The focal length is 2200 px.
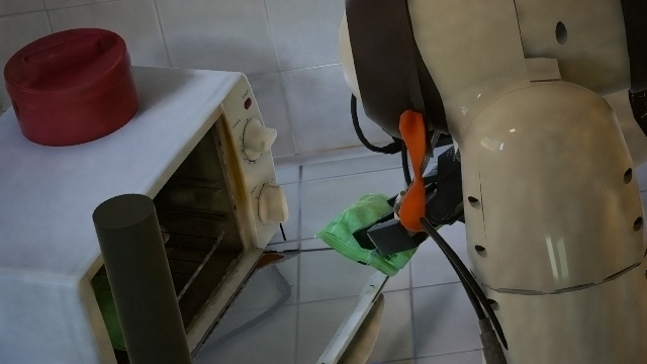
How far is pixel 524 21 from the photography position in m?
1.312

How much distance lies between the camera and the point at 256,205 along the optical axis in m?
2.161

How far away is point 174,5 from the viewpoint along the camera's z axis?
226.3cm

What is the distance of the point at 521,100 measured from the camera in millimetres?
1281

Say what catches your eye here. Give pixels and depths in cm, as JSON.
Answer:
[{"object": "red round container", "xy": [86, 101], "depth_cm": 204.3}]

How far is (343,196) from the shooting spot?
2.290 m

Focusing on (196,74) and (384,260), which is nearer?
(384,260)

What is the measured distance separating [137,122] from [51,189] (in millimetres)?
123

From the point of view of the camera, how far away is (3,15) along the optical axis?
227.1 centimetres

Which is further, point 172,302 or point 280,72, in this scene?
point 280,72

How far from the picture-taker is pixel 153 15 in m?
2.270

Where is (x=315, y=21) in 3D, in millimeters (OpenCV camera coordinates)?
(-8, -165, 2272)

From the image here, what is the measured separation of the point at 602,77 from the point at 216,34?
99.4cm

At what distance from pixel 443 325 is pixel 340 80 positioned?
1.152 feet

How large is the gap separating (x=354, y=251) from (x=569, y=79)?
686mm

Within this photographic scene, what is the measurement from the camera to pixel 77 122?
2051mm

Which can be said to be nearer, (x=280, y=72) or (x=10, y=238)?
(x=10, y=238)

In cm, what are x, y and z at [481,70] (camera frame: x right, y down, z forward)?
(9.4, -6.6, 131.2)
